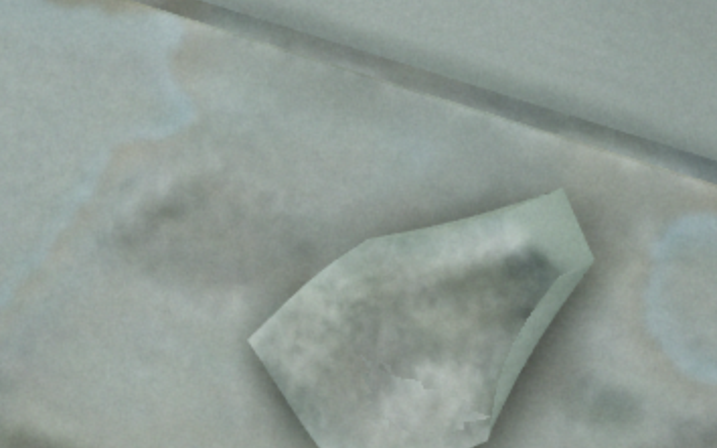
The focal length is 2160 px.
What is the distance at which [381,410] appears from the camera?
0.30 meters

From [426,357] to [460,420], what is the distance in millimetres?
10

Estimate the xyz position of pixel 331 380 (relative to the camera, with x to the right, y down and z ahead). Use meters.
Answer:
(-0.004, 0.022, 0.302)

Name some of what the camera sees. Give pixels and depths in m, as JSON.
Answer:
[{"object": "pale angular scrap", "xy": [369, 380], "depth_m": 0.299}]

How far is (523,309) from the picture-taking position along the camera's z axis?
0.30 metres

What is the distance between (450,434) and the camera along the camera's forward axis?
0.983 feet

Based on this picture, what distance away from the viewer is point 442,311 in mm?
301

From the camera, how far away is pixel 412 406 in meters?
0.30

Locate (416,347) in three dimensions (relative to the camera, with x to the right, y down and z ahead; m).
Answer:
(0.008, 0.017, 0.298)

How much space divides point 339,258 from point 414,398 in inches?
0.99

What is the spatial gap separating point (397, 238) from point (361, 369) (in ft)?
0.07

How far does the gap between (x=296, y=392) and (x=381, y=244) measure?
2.5cm

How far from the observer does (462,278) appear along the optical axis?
0.997 ft

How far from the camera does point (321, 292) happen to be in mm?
308

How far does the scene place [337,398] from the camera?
30.1 centimetres
